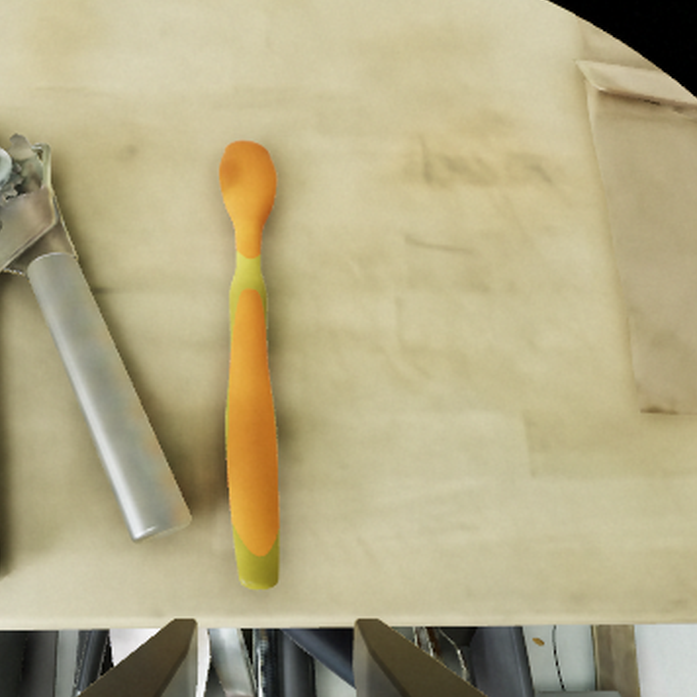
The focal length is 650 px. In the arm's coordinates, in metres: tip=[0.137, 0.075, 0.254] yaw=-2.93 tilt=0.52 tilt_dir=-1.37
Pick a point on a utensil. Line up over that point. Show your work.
Utensil: pixel (228, 647)
Where the gripper would land: (262, 633)
Gap right in the picture ≈ -0.018 m
Gap up in the picture ≈ -0.006 m
Picture right, in the arm's axes = (cos(yaw), sin(yaw)) = (cos(-2.93), sin(-2.93)) = (-0.978, -0.210)
Picture up, in the arm's axes = (-sin(yaw), cos(yaw)) = (0.210, -0.978)
Move = gap right × picture right + gap up × picture up = -0.018 × (-0.978, -0.210) + (-0.006) × (0.210, -0.978) = (0.016, 0.010) m
Target = tip + move = (0.137, 0.075) + (0.016, 0.010) = (0.153, 0.085) m
Distance to move = √(0.016² + 0.010²) = 0.019 m
Lined up before the move (within 0.02 m)? 0.019 < 0.02, so yes
